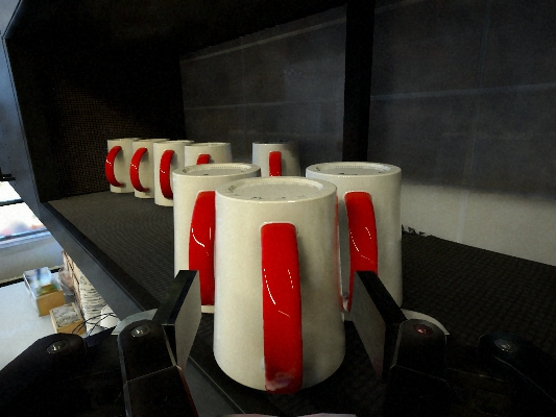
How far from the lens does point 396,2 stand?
0.409 metres

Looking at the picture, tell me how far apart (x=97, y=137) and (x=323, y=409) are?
738mm

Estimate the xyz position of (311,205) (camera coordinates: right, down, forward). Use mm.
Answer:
(17, -1, 176)

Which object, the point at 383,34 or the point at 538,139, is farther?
the point at 383,34

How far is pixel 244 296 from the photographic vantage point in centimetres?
18.5

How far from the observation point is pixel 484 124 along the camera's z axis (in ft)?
1.207

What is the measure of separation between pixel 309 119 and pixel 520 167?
0.291 metres

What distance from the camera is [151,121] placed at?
2.648 feet

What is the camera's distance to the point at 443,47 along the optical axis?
38.2cm

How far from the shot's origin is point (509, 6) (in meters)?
0.333

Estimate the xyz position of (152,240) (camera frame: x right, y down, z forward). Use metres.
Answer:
(-0.164, 0.042, 0.437)

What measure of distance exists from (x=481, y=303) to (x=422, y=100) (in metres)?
0.242

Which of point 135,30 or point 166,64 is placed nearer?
point 135,30

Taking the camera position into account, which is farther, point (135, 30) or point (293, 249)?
point (135, 30)

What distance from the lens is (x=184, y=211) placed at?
0.852 feet

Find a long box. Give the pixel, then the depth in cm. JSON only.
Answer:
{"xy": [41, 289], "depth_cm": 152.1}

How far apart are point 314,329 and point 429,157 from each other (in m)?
0.308

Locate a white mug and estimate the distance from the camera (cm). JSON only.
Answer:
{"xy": [258, 224], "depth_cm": 17.4}

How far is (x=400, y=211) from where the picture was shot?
0.848 feet
